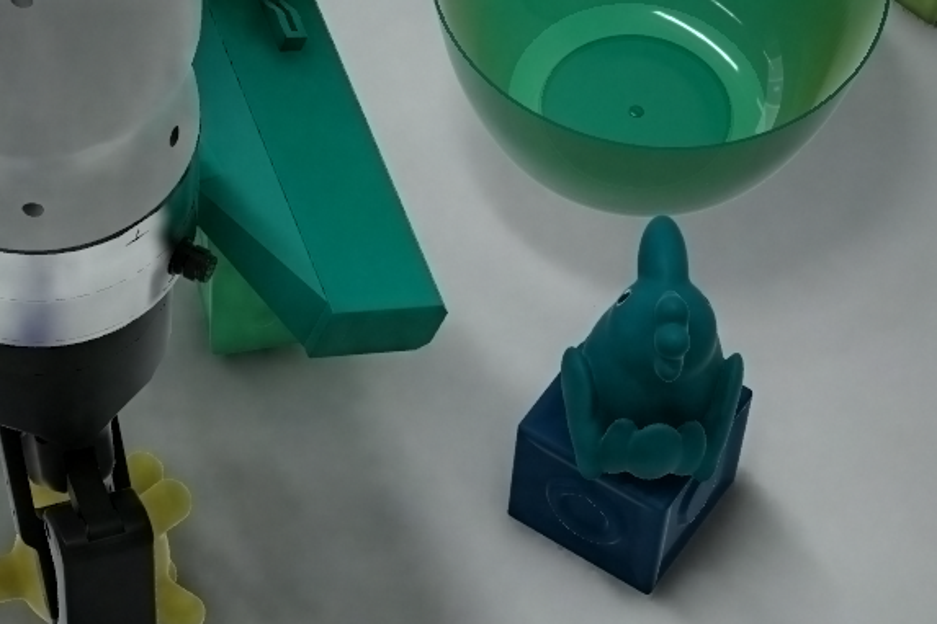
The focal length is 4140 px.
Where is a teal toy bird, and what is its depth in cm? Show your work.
Pixel: (651, 402)
Edges: (650, 478), (654, 217)
Size in pixels = √((654 − 650)² + (478 − 217)²) = 261 px
True size ≈ 8.0 cm
Distance = focal length × true size / size in pixels = 4140 × 8.0 / 261 = 126.9 cm
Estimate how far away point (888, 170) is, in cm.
140.8
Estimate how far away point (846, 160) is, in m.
1.410
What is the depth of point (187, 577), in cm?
131.8
